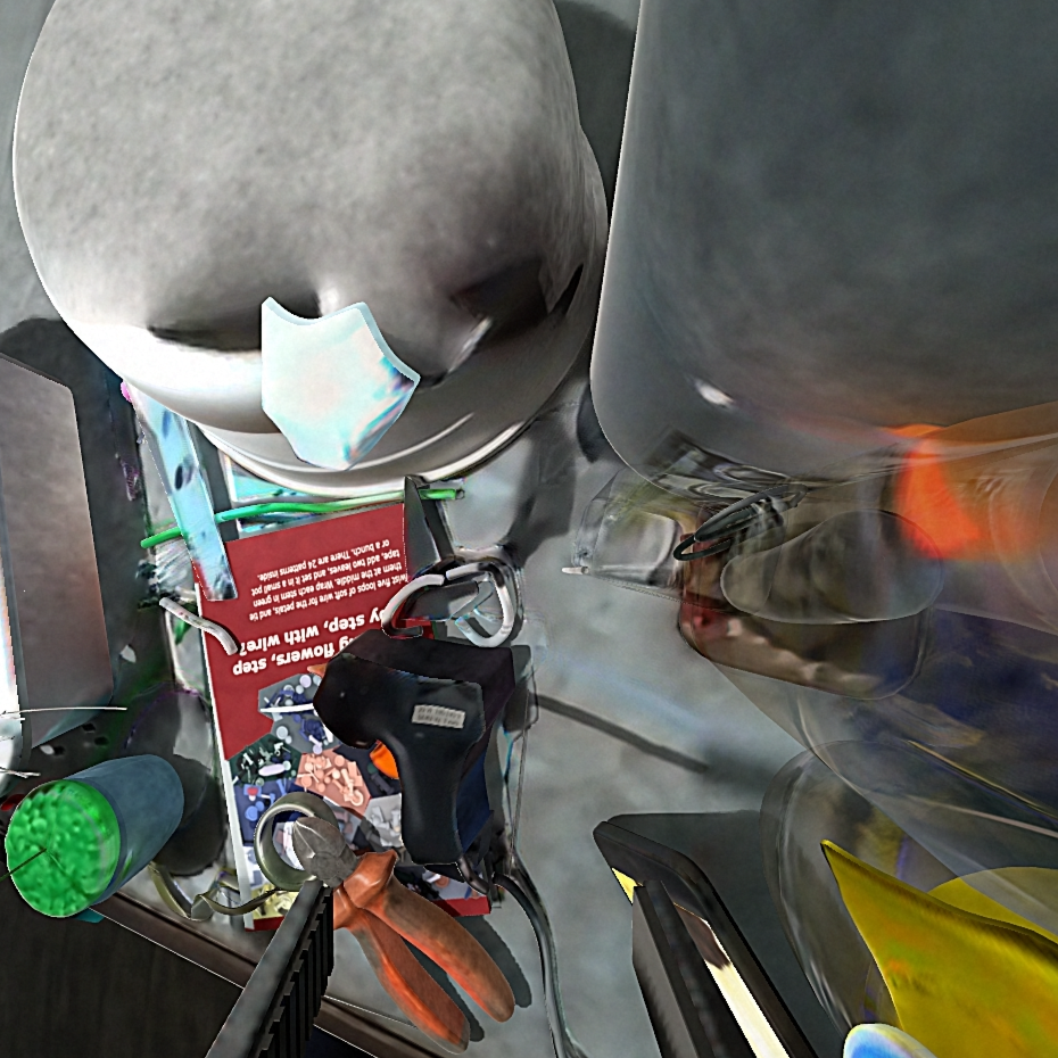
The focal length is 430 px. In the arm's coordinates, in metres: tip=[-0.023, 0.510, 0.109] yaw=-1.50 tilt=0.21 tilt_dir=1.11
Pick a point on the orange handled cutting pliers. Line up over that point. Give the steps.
Orange handled cutting pliers: at (395, 906)
Spot straight below the gripper: (528, 701)
Gap right in the image ≈ -0.071 m
Gap up in the image ≈ -0.103 m
Image right, in the arm's axes = (cos(yaw), sin(yaw)) = (cos(-1.50), sin(-1.50)) = (0.071, -0.997)
Image up, in the arm's axes = (-sin(yaw), cos(yaw)) = (0.997, 0.071)
Move = gap right * image right + gap up * image up = -0.071 * (0.071, -0.997) + (-0.103) * (0.997, 0.071) = (-0.108, 0.063) m
Target = tip + move = (-0.023, 0.510) + (-0.108, 0.063) = (-0.131, 0.573) m
Length of the move = sqrt((-0.108)^2 + 0.063^2) = 0.125 m
Lined up before moving (within 0.02 m)? 0.125 >= 0.02, so no
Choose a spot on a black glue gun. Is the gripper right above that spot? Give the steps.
Black glue gun: at (428, 715)
Spot straight below the gripper: (528, 701)
Gap right in the image ≈ -0.051 m
Gap up in the image ≈ 0.002 m
Image right, in the arm's axes = (cos(yaw), sin(yaw)) = (cos(-1.50), sin(-1.50)) = (0.071, -0.997)
Image up, in the arm's axes = (-sin(yaw), cos(yaw)) = (0.997, 0.071)
Move = gap right * image right + gap up * image up = -0.051 * (0.071, -0.997) + 0.002 * (0.997, 0.071) = (-0.002, 0.051) m
Target = tip + move = (-0.023, 0.510) + (-0.002, 0.051) = (-0.025, 0.561) m
Length of the move = sqrt((-0.002)^2 + 0.051^2) = 0.051 m
Lined up (within 0.02 m)? 0.051 >= 0.02, so no
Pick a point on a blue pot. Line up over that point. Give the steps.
Blue pot: at (131, 801)
Spot straight below the gripper: (528, 701)
Gap right in the image ≈ -0.233 m
Gap up in the image ≈ -0.058 m
Image right, in the arm's axes = (cos(yaw), sin(yaw)) = (cos(-1.50), sin(-1.50)) = (0.071, -0.997)
Image up, in the arm's axes = (-sin(yaw), cos(yaw)) = (0.997, 0.071)
Move = gap right * image right + gap up * image up = -0.233 * (0.071, -0.997) + (-0.058) * (0.997, 0.071) = (-0.074, 0.228) m
Target = tip + move = (-0.023, 0.510) + (-0.074, 0.228) = (-0.097, 0.738) m
Length of the move = sqrt((-0.074)^2 + 0.228^2) = 0.240 m
Lined up before moving (within 0.02 m)? 0.240 >= 0.02, so no
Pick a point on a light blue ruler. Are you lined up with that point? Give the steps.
Light blue ruler: at (196, 519)
Spot straight below the gripper: (528, 701)
Gap right in the image ≈ -0.221 m
Gap up in the image ≈ 0.112 m
Image right, in the arm's axes = (cos(yaw), sin(yaw)) = (cos(-1.50), sin(-1.50)) = (0.071, -0.997)
Image up, in the arm's axes = (-sin(yaw), cos(yaw)) = (0.997, 0.071)
Move = gap right * image right + gap up * image up = -0.221 * (0.071, -0.997) + 0.112 * (0.997, 0.071) = (0.096, 0.228) m
Target = tip + move = (-0.023, 0.510) + (0.096, 0.228) = (0.073, 0.738) m
Length of the move = sqrt(0.096^2 + 0.228^2) = 0.247 m
Lined up (within 0.02 m)? 0.247 >= 0.02, so no
